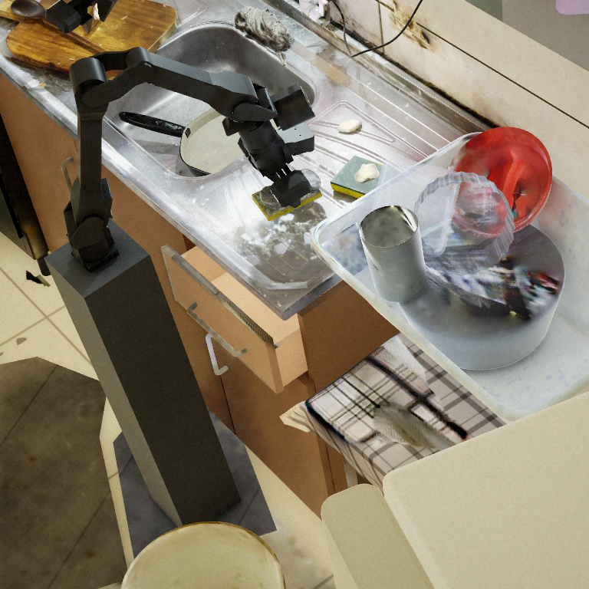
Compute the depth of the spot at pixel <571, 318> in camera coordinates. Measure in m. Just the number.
2.41
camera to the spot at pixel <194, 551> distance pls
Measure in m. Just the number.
2.69
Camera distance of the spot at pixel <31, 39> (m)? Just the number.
3.03
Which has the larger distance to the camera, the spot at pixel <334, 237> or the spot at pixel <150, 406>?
spot at pixel <150, 406>
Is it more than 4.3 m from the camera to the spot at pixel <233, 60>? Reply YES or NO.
NO
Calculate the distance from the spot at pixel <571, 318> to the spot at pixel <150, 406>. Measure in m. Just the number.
0.83
